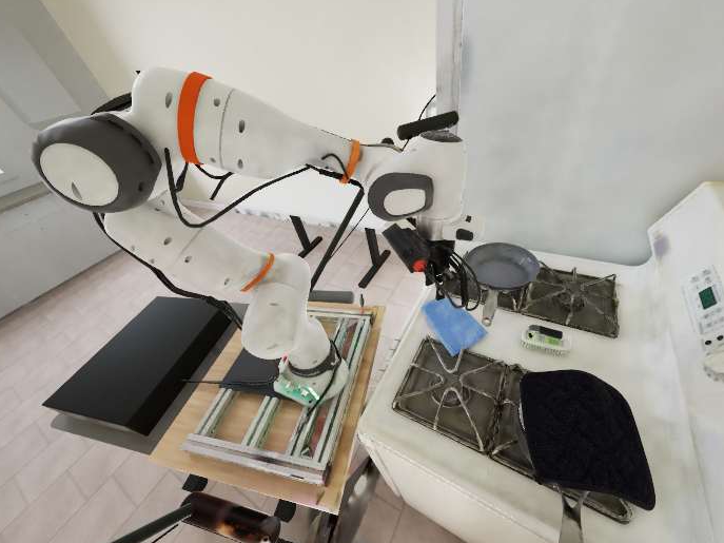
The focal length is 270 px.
which one is more distant the black cloth mitt at (571, 447) or the tall flat panel at (445, 59)
the tall flat panel
What's the distance to the stove burner at (615, 303) from the camera position (inches)?
27 inches
Does the grey frying pan at (507, 275) appear closer to the camera than the surface at (463, 173) in this picture? Answer yes or no.
no
how much further is the surface at (397, 538) than the surface at (583, 121) from the cam
I need it in inches.
17 inches
Tell me the distance from the camera to the surface at (566, 209). I need it in inches.
32 inches
Okay, the surface at (309, 522) versus the surface at (624, 348): which one's closer to the camera?
the surface at (624, 348)
How far are the grey frying pan at (507, 275) and the surface at (583, 121) from each other (inches)?
17 inches
